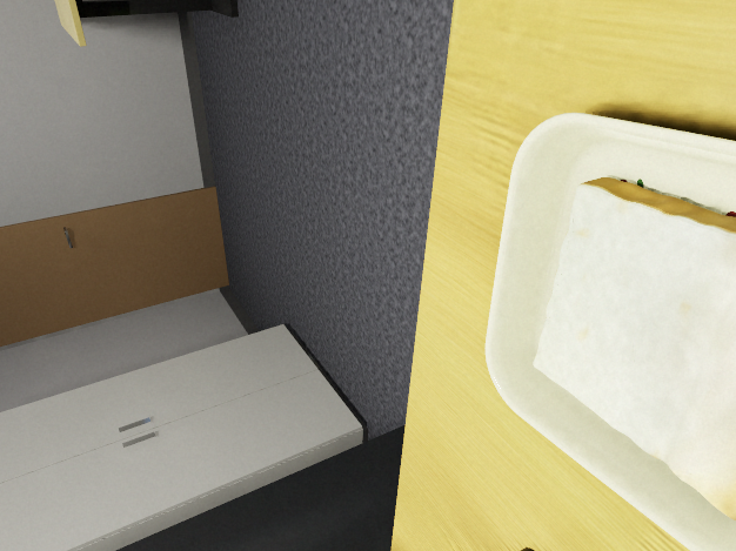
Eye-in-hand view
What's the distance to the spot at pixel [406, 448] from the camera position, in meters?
The spot at pixel [406, 448] sits about 0.458 meters away.
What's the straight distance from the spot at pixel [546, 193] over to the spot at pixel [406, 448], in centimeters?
approx 28.9 centimeters
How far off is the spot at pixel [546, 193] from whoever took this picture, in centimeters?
That's 24.6 centimeters.
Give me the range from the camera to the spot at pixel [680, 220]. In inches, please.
Its depth is about 7.5 inches.
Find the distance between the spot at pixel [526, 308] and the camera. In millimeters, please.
Around 274 millimeters.
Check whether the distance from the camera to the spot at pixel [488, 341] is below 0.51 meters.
Yes
